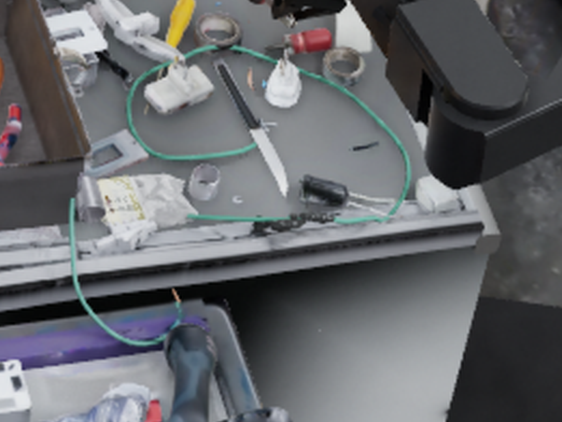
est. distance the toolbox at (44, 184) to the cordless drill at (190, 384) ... 0.9 ft
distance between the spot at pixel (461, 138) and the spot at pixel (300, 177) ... 1.6 ft
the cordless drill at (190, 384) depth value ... 9.3 ft
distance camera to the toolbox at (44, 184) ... 9.4 ft
